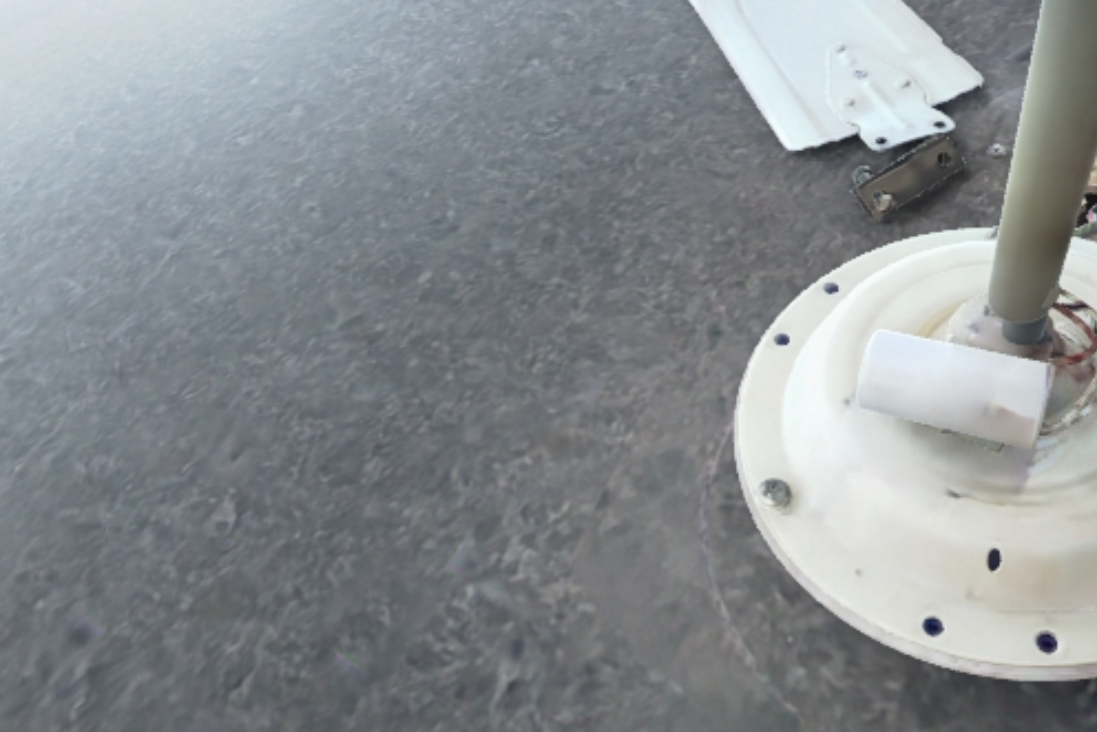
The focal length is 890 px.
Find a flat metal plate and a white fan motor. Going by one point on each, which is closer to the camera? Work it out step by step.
Flat metal plate: pixel (890, 195), depth ≈ 46.6 cm
White fan motor: pixel (901, 412), depth ≈ 28.1 cm
Depths: 28.1 < 46.6
Answer: white fan motor
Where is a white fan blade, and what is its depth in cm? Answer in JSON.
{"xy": [879, 65], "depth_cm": 53.1}
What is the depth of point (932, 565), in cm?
28.8
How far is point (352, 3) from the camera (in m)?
0.736
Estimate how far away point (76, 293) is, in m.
0.577
